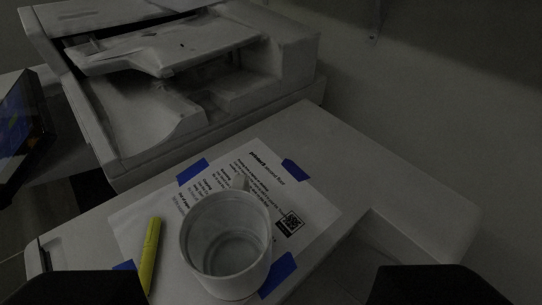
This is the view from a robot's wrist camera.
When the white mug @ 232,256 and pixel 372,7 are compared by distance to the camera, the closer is the white mug @ 232,256.
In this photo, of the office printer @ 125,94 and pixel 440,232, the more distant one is the office printer @ 125,94.
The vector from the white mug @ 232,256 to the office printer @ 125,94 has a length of 432 millimetres.
